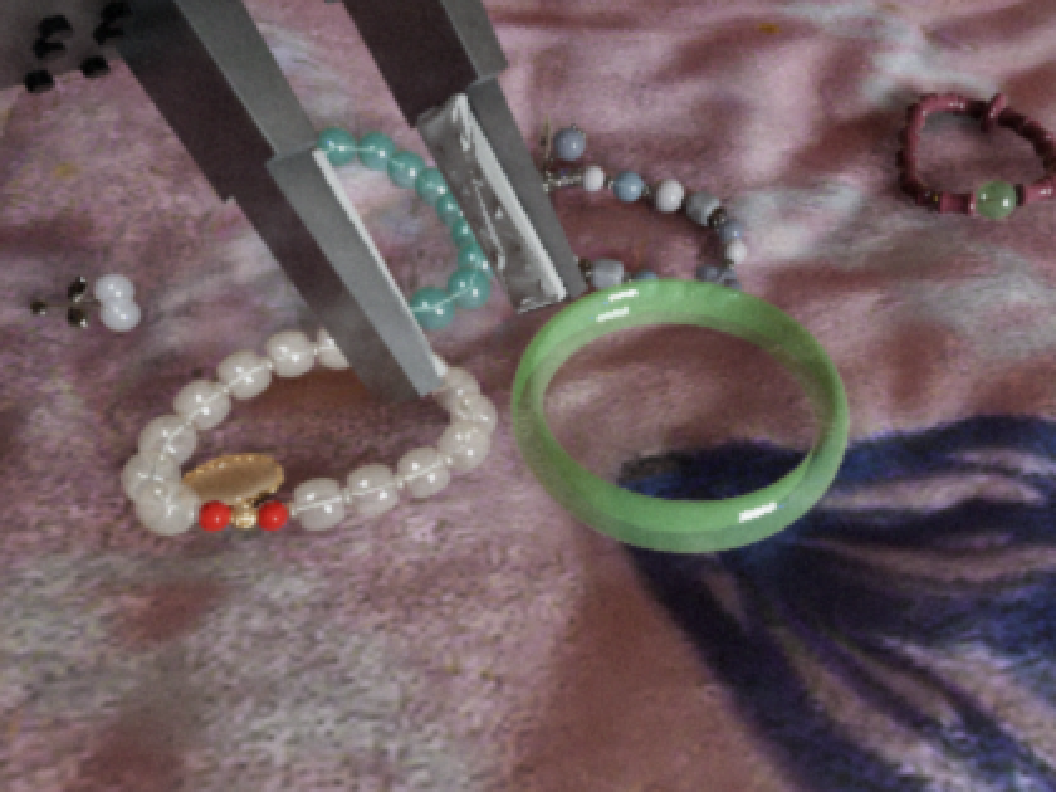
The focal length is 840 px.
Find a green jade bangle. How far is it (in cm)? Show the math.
Position in the image: (808, 353)
Opposite edges: (512, 416), (849, 416)
Size in pixels = 849 - 512 = 337 px
Real size ~ 7.3 cm
Depth = focal length * real size / size in pixels = 840 * 7.3 / 337 = 18.2 cm
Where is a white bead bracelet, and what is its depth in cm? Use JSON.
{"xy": [217, 481], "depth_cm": 16.3}
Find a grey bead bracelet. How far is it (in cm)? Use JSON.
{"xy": [632, 189], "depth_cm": 24.4}
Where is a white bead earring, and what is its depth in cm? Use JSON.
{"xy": [114, 290], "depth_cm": 19.2}
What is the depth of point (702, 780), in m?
0.134
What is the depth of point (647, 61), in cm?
29.5
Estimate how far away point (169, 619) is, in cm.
14.4
